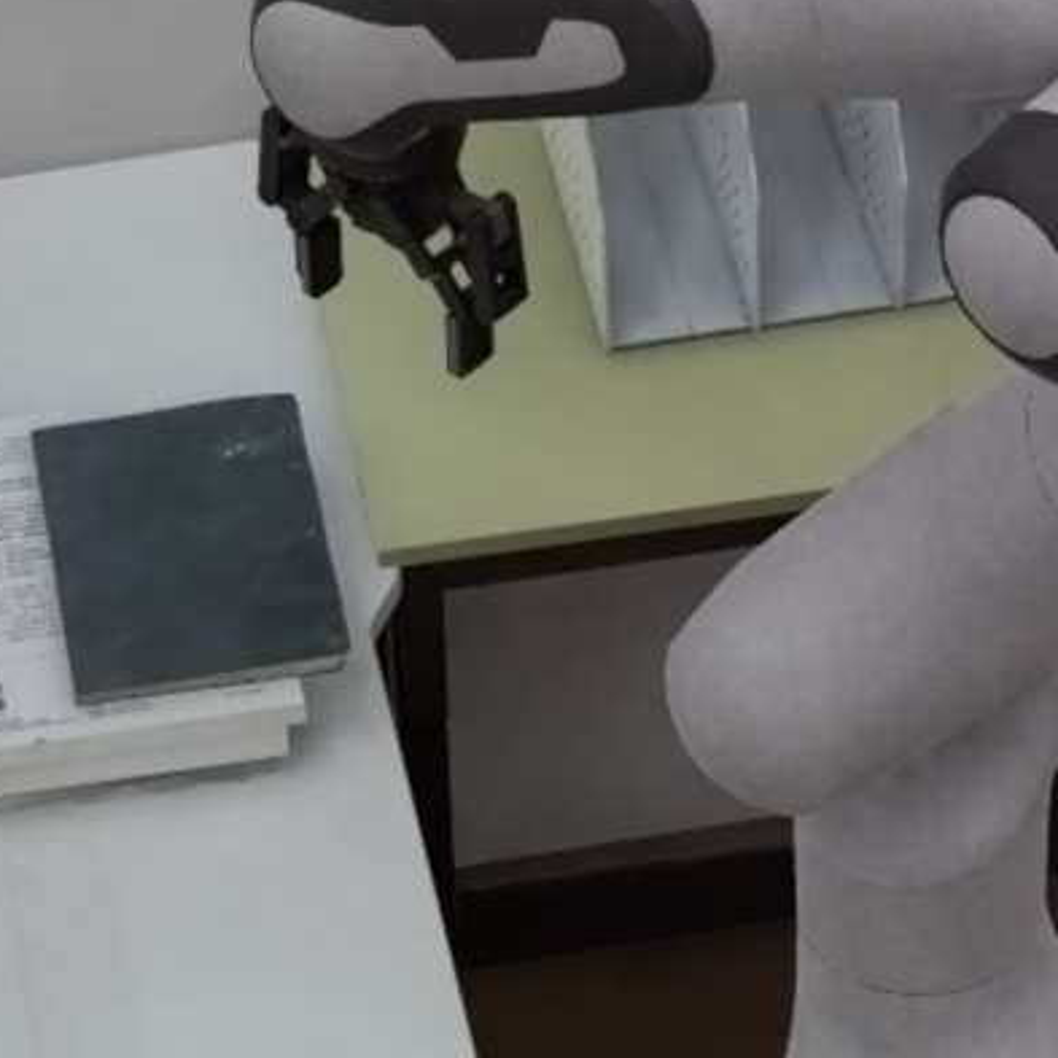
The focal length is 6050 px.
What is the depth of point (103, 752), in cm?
309.3
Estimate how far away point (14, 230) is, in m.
3.485
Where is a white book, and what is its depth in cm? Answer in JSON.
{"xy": [17, 639], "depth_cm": 314.3}
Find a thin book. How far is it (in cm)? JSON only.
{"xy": [200, 485], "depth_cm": 320.9}
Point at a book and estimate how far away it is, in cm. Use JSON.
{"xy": [141, 757], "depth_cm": 310.3}
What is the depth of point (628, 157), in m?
3.459
